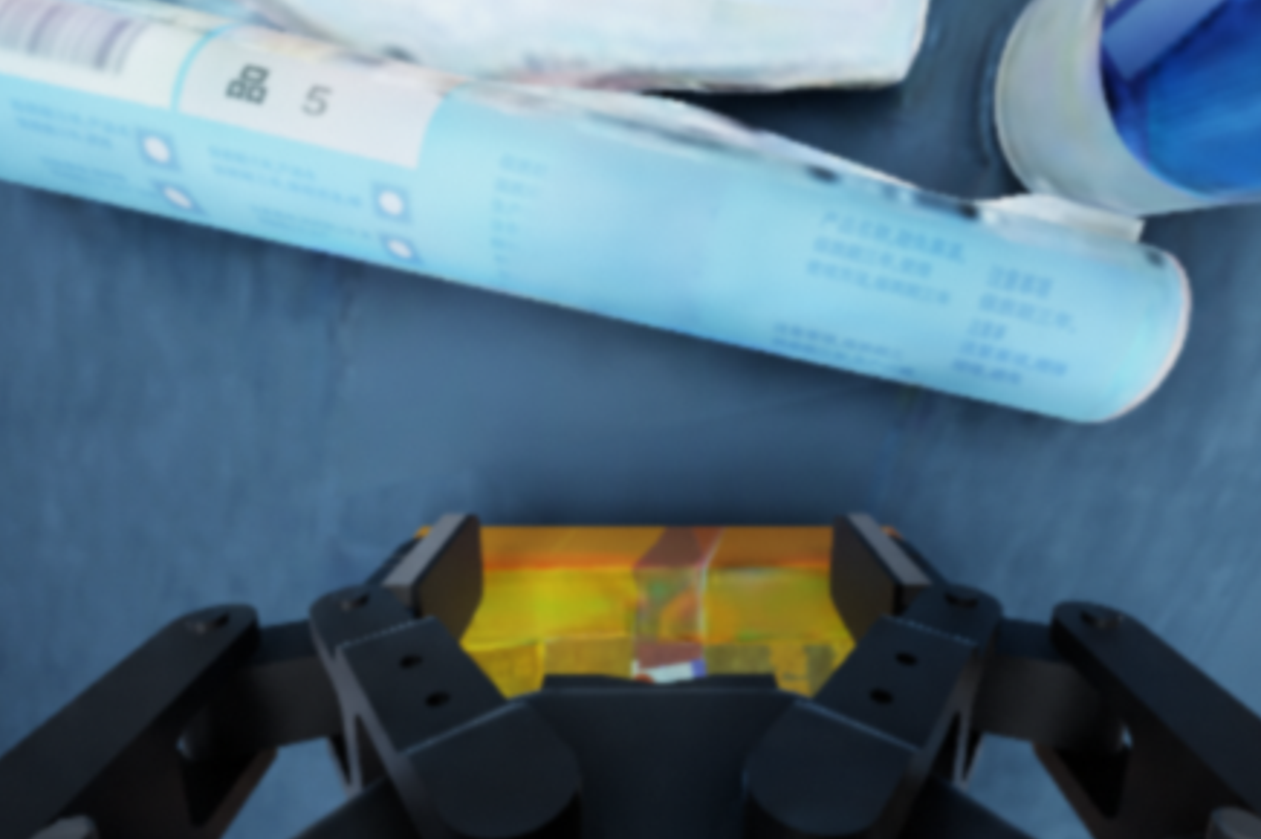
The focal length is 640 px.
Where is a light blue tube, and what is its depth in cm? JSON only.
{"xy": [137, 120], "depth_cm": 13.0}
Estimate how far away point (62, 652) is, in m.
0.209
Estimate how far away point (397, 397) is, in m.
0.191
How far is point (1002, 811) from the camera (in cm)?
22.9
